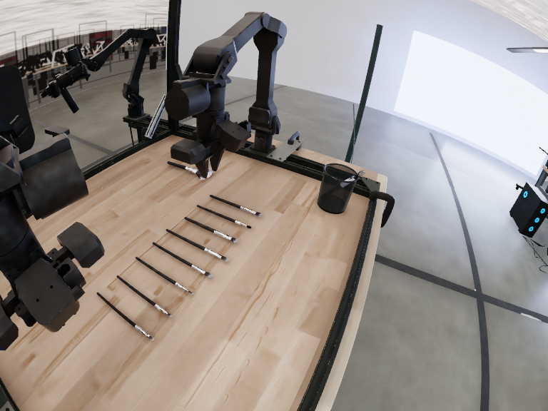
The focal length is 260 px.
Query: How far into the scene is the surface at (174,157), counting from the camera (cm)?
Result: It's about 46.2 centimetres away.
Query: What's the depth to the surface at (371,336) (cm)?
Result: Its depth is about 111.8 centimetres.
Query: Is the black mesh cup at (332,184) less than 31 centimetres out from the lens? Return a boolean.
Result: false
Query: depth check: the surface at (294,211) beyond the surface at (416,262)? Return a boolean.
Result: false
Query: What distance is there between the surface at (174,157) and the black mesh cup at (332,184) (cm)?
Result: My estimate is 34.6 centimetres.
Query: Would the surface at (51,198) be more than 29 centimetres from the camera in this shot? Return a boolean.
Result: false
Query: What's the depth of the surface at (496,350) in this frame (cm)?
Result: Its depth is about 98.6 centimetres.
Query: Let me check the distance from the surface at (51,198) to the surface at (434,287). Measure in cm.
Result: About 180.8 centimetres.
